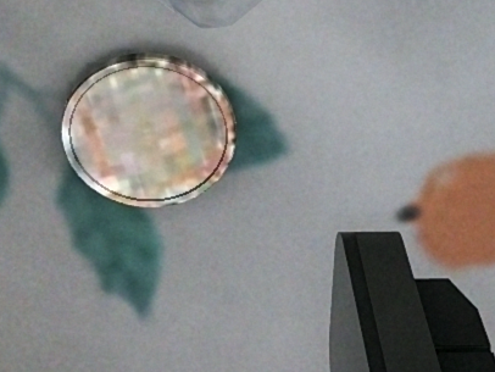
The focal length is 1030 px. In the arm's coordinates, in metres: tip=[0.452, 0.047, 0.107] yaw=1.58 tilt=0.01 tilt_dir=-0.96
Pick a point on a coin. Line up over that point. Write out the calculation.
Coin: pixel (184, 143)
Going straight down, the gripper lands at: (156, 152)
Error right in the picture ≈ 0.004 m
Error up in the picture ≈ 0.002 m
Picture right, in the arm's axes = (cos(yaw), sin(yaw)) = (cos(1.58), sin(1.58)) = (-0.009, 1.000)
Picture up, in the arm's axes = (-sin(yaw), cos(yaw)) = (-1.000, -0.009)
Move = error right × picture right + error up × picture up = 0.004 × (-0.009, 1.000) + 0.002 × (-1.000, -0.009) = (-0.002, 0.004) m
Goal = tip + move = (0.452, 0.047) + (-0.002, 0.004) = (0.450, 0.051) m
Distance to move = √((-0.002)² + 0.004²) = 0.004 m
Lined up before moving (within 0.02 m)? 0.004 < 0.02, so yes
